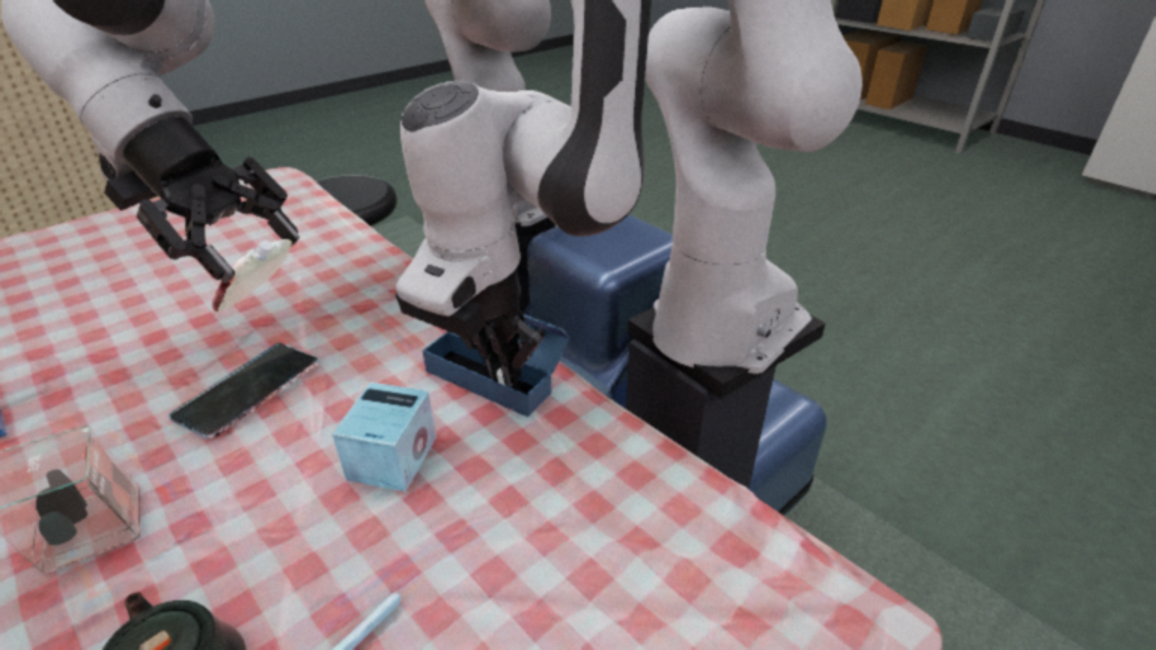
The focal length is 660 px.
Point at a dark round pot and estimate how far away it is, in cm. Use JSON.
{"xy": [212, 638], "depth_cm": 49.9}
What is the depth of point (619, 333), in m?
1.042
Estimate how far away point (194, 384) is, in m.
0.821
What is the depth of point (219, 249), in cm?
110.4
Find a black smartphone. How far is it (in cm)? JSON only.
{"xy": [200, 414], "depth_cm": 76.2}
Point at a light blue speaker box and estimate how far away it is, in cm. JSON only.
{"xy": [380, 416], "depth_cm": 67.0}
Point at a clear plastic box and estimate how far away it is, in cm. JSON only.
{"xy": [92, 512], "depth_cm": 59.4}
